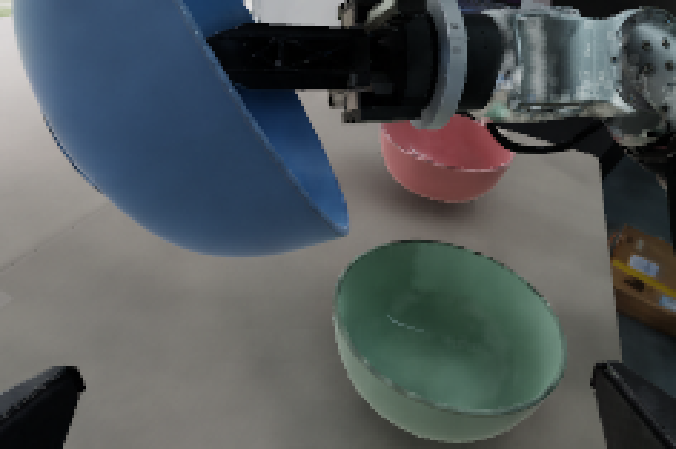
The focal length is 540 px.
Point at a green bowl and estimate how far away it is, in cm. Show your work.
Location: (436, 370)
Endpoints: (359, 254), (523, 418)
Apparent size = sqrt((523 - 359)**2 + (418 - 254)**2) = 232 px
Physical size ~ 13.1 cm
Depth = focal length * physical size / apparent size = 540 * 13.1 / 232 = 30.5 cm
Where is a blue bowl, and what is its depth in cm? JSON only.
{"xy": [118, 52], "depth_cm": 11.6}
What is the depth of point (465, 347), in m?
0.353
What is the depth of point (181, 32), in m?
0.114
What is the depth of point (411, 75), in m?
0.239
